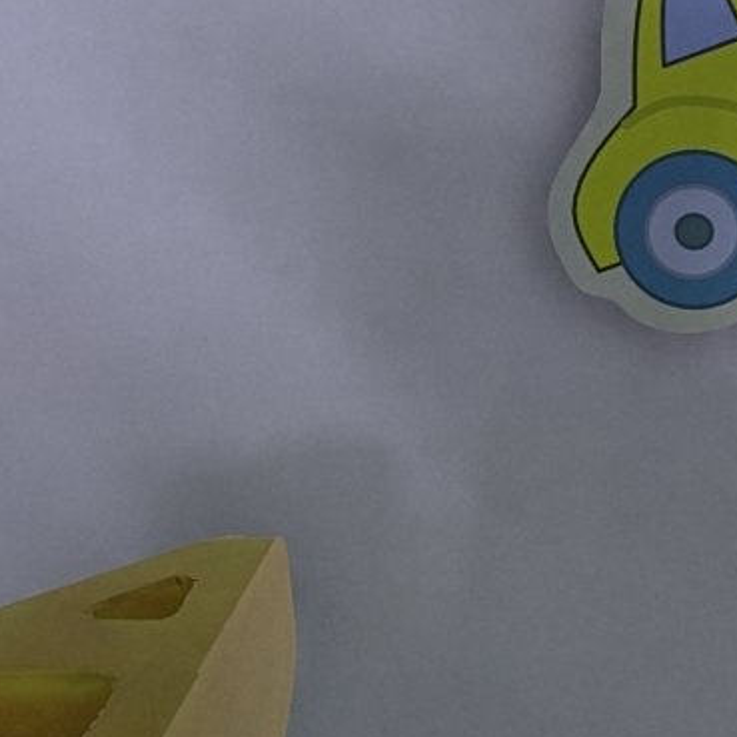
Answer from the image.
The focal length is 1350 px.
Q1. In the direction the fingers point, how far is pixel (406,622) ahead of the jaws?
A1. 0.031 metres

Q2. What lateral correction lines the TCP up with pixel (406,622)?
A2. Left by 0.016 metres

